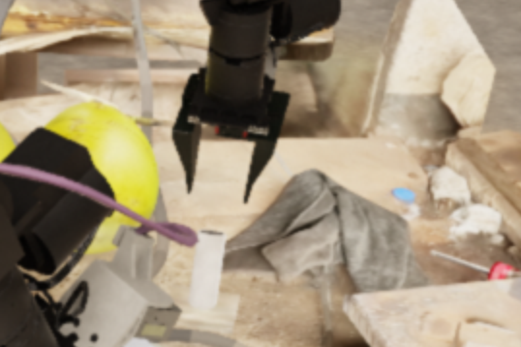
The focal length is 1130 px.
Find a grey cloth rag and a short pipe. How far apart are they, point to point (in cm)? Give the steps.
Grey cloth rag: pixel (347, 243), depth ≈ 130.0 cm
Short pipe: pixel (210, 307), depth ≈ 121.4 cm
Gap in the image plane ≈ 17.8 cm
Depth gap = 130.0 − 121.4 = 8.6 cm
Distance = √(gap in the image plane² + depth gap²) = √(17.8² + 8.6²) = 19.8 cm
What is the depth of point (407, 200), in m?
1.442
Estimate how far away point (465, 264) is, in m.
1.287
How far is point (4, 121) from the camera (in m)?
1.607
